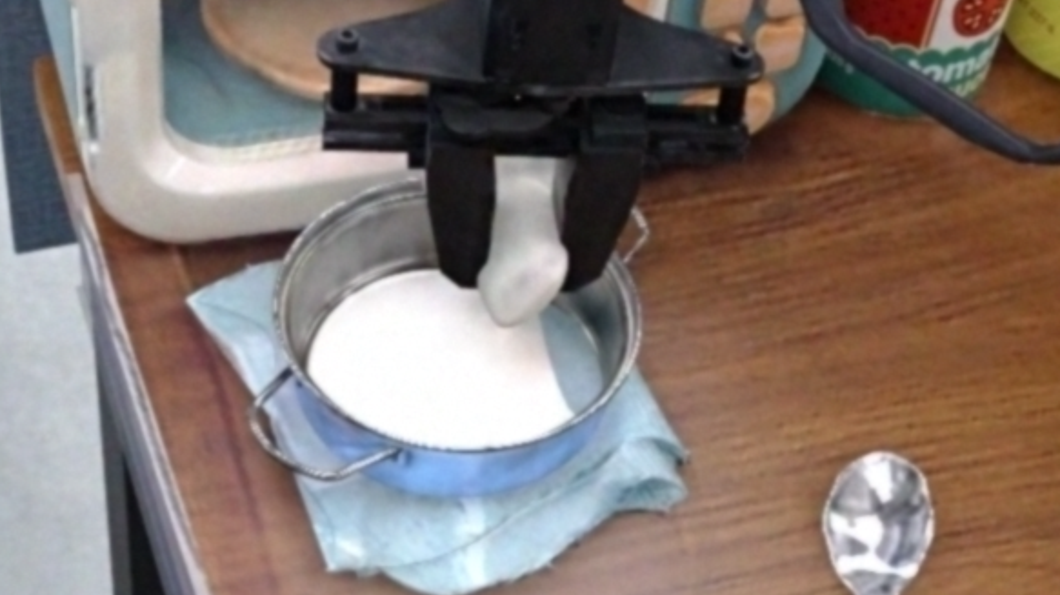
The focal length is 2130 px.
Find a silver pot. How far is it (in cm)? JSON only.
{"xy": [359, 319], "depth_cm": 61.1}
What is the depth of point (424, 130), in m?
0.50
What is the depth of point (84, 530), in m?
1.38
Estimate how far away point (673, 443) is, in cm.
59.4
